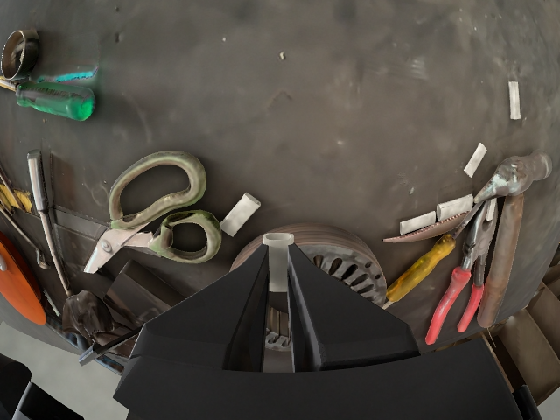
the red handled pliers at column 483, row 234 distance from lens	6.8 inches
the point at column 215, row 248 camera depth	6.7 inches
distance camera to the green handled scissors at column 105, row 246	7.0 inches
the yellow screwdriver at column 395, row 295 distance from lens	7.6 inches
